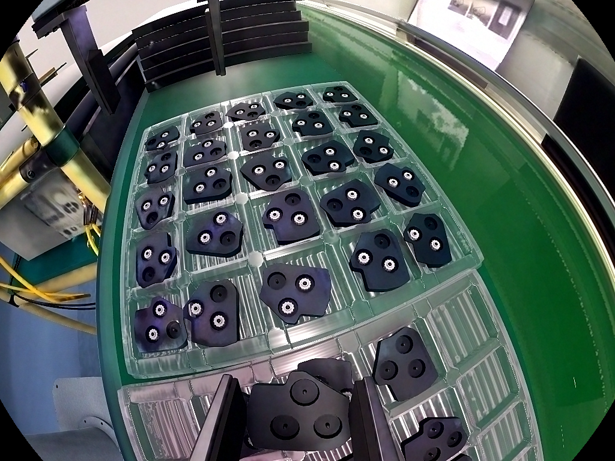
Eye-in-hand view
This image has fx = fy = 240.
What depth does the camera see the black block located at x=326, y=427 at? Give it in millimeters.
82mm
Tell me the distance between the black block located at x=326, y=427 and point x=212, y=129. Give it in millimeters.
286mm
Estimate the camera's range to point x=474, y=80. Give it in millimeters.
357mm
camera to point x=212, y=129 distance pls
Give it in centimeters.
24.7cm
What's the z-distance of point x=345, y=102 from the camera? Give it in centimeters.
27.5cm
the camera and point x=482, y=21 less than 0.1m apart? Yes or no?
No
